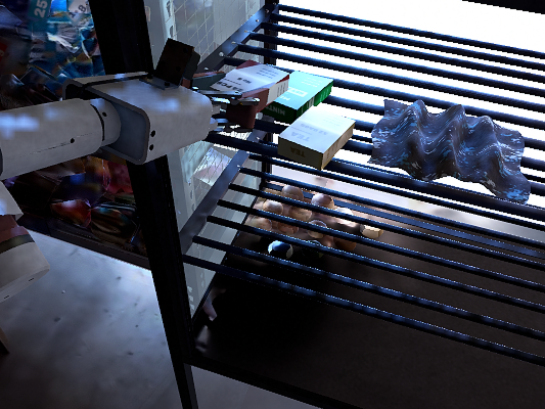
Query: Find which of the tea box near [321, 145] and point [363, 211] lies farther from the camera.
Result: point [363, 211]
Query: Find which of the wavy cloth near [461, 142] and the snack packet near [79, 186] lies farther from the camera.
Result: the snack packet
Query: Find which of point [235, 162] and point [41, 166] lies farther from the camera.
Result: point [235, 162]
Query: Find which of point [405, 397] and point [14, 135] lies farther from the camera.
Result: point [405, 397]
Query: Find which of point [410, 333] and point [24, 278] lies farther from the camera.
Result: point [410, 333]
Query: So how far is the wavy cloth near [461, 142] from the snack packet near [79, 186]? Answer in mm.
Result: 899mm
